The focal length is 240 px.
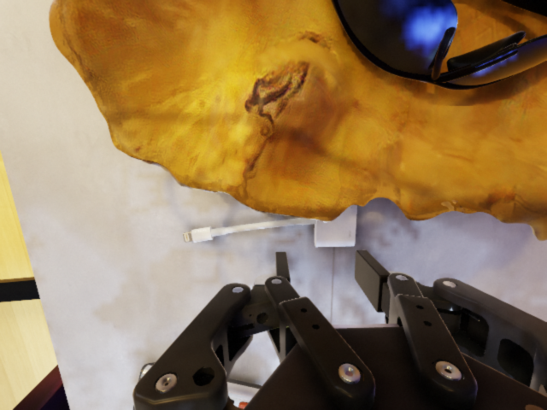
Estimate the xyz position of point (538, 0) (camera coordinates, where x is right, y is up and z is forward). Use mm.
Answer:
(125, 96, 113)

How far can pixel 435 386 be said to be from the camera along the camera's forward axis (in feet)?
0.192

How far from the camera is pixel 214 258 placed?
0.173m

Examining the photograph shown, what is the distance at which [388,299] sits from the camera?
116mm

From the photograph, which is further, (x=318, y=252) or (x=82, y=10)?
(x=318, y=252)

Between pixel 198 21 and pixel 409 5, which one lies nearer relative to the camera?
pixel 409 5

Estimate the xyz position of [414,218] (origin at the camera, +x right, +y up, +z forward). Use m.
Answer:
(0.068, -0.006, 0.115)

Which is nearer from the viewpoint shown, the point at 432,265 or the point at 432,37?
the point at 432,37

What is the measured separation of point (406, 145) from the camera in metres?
0.130

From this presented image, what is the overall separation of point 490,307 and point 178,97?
161 millimetres

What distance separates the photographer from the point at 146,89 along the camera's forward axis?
0.113 metres

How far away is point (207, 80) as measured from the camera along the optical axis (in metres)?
0.120

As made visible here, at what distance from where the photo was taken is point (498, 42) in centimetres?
10.4

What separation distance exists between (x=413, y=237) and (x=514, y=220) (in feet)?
0.186

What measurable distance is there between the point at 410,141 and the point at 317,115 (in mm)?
58

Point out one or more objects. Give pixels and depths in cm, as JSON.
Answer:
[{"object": "white cable adapter", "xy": [332, 231], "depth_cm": 15.8}]

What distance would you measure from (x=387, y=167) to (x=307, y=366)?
0.100 meters

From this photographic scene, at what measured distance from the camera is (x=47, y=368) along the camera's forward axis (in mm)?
1127
